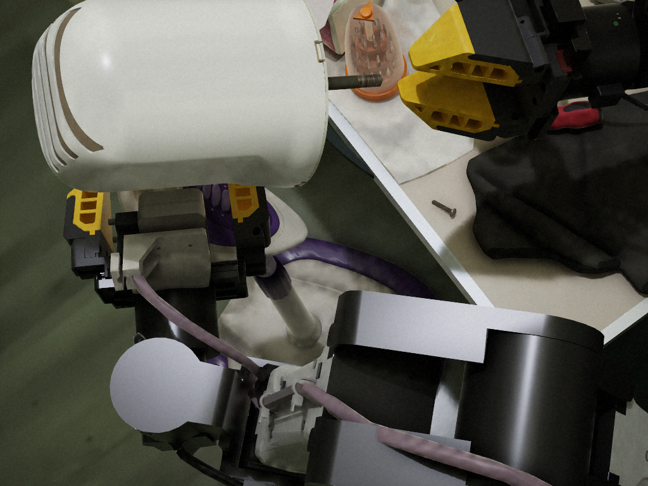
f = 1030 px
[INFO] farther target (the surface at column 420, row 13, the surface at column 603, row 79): surface at column 420, row 13
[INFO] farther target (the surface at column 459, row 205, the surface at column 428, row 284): surface at column 428, row 284
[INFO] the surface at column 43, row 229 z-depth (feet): 5.0
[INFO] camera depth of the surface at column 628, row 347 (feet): 4.5
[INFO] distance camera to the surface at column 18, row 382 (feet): 4.8
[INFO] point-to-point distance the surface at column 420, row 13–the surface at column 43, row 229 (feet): 2.6
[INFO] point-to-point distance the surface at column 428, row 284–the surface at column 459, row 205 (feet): 1.8
